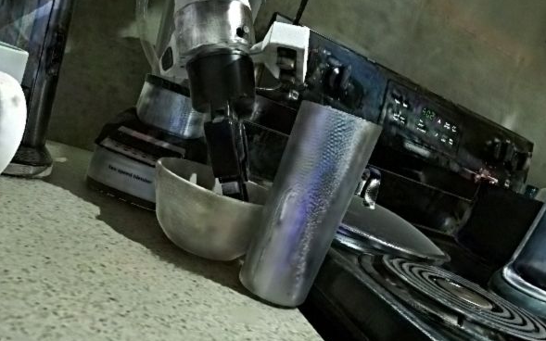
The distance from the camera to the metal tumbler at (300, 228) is 38.3 centimetres.
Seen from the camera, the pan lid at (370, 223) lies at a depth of 55.3 centimetres.
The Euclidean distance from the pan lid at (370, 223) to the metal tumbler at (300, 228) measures 19.9 centimetres.
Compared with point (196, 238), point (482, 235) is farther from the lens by 35.3 centimetres.
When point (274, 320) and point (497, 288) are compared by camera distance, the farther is point (497, 288).
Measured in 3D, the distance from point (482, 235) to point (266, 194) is 46.9 centimetres.
